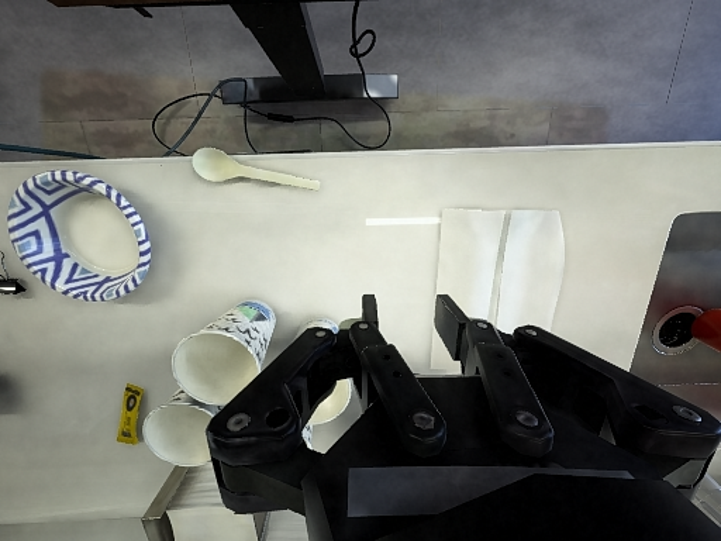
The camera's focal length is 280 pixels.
How far is the plastic spoon at (224, 165) beyond where the jaws currently end, along the gripper axis? Reply in plain English.
The approach depth from the fingertips to the plastic spoon at (224, 165) is about 202 millimetres.
how far forward must the claw go to be level with pixel (193, 162)
Reply in plain English.
Projected onto the approach axis, the distance from the fingertips to pixel (193, 162) comes to 193 millimetres.
Report fingertip-to-paper cup at (240, 351) range. Reply in plain English.
The distance separating the paper cup at (240, 351) from the fingertips is 284 millimetres.
What's the gripper-frame vertical offset between the gripper's line and the plastic spoon at (224, 165)? Reply in plain English.
In the gripper's own frame, the plastic spoon at (224, 165)'s up/down displacement from the approach line is 91 millimetres up.
